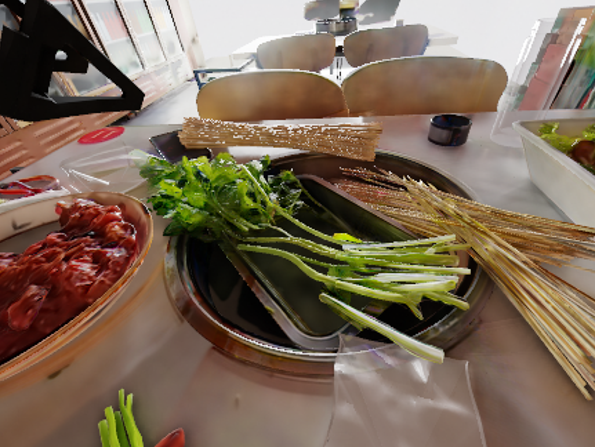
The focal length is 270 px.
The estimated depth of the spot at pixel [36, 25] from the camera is 151 millimeters.
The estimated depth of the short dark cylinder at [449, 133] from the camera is 437 millimeters.
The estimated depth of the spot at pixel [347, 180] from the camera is 502 millimeters.
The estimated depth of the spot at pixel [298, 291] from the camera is 328 millimeters.
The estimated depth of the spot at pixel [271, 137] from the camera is 478 millimeters.
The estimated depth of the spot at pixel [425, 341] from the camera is 210 millimeters.
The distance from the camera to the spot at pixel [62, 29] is 161 millimeters.
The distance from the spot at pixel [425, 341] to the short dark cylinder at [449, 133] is 364 millimeters.
